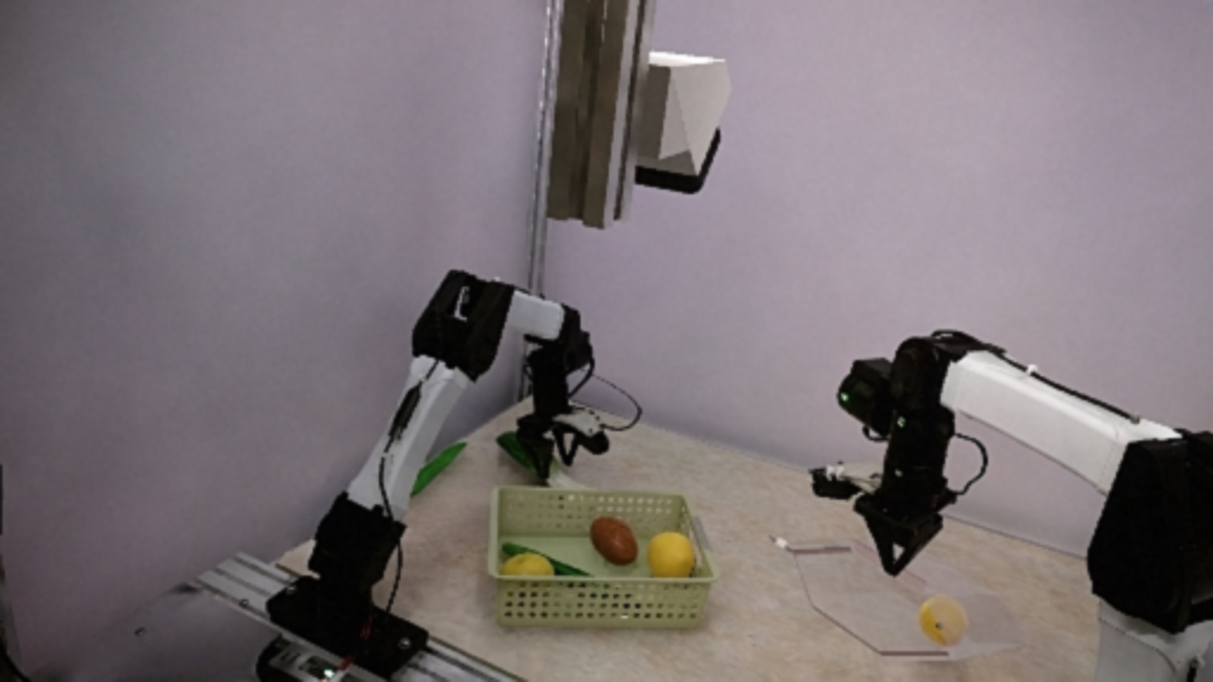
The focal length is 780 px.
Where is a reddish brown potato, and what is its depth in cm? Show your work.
Position in the image: (605, 538)
Opposite edges: (594, 520), (634, 561)
Apparent size = √((634 − 594)² + (561 − 520)²) = 57 px
Actual size ≈ 8.2 cm
Depth = focal length × actual size / apparent size = 780 × 8.2 / 57 = 112.2 cm
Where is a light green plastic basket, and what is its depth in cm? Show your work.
Position in the image: (669, 609)
Opposite edges: (488, 556), (712, 556)
Apparent size = 712 − 488 = 224 px
Actual size ≈ 29.6 cm
Depth = focal length × actual size / apparent size = 780 × 29.6 / 224 = 103.1 cm
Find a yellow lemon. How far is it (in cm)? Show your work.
Position in the image: (676, 560)
Opposite edges: (647, 555), (694, 555)
Apparent size = 694 − 647 = 47 px
Actual size ≈ 6.6 cm
Depth = focal length × actual size / apparent size = 780 × 6.6 / 47 = 109.5 cm
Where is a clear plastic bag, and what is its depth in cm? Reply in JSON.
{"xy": [865, 602], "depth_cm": 102.4}
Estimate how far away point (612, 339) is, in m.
1.61
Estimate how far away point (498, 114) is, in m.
1.40
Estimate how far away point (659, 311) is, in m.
1.55
